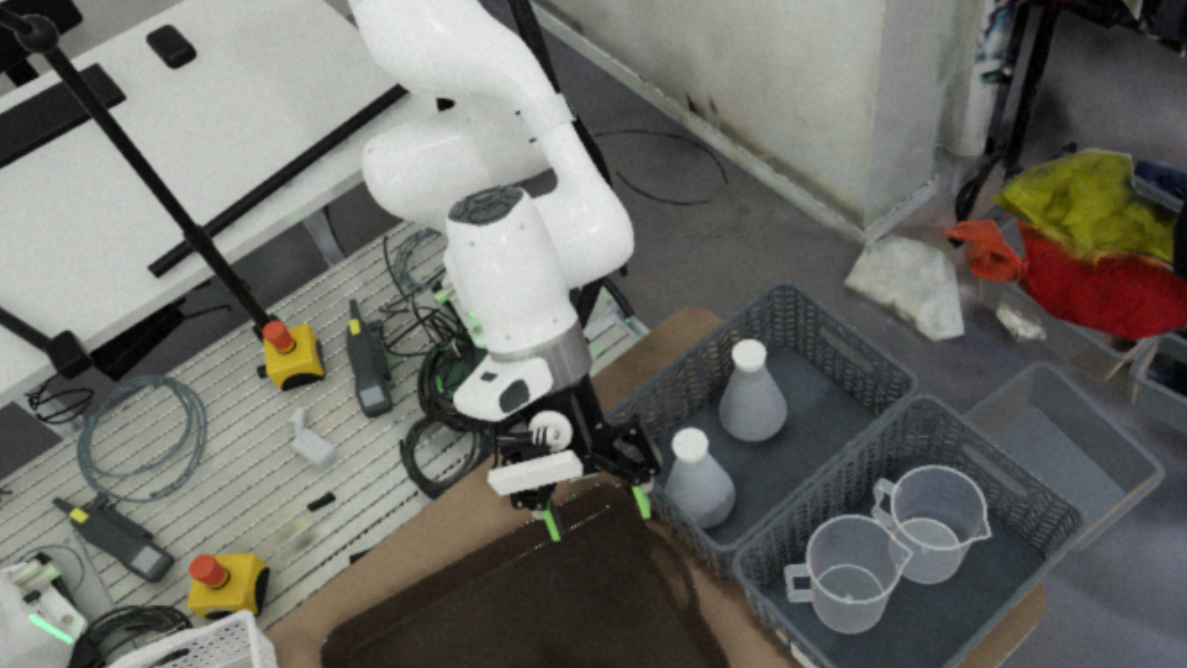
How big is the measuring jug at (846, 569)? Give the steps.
Actual span ~ 9.4 cm
Opposite edges: (808, 544), (888, 597)
Span in pixels = sqrt((888 - 808)**2 + (597 - 544)**2) = 96 px
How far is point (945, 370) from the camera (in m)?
2.230
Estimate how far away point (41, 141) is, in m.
1.647
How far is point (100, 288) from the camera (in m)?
1.444
